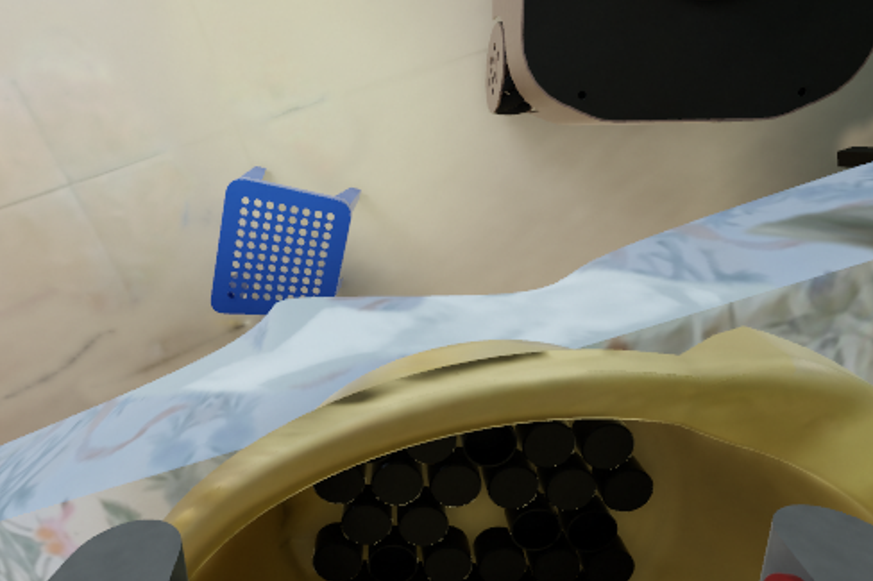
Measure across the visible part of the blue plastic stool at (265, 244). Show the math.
Actual size ≈ 19.9 cm
Edges: (220, 235), (343, 261)
Size in pixels = √((343 − 220)² + (261 − 235)²) = 126 px
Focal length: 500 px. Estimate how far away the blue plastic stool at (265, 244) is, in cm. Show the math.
Distance from the camera = focal length × actual size ÷ size in pixels = 500 × 19.9 ÷ 126 = 79.0 cm
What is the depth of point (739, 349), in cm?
17.5
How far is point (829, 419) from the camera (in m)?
0.17
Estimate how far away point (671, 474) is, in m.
0.35
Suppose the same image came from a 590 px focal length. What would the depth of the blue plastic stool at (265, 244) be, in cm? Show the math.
Distance from the camera = focal length × actual size ÷ size in pixels = 590 × 19.9 ÷ 126 = 93.2 cm
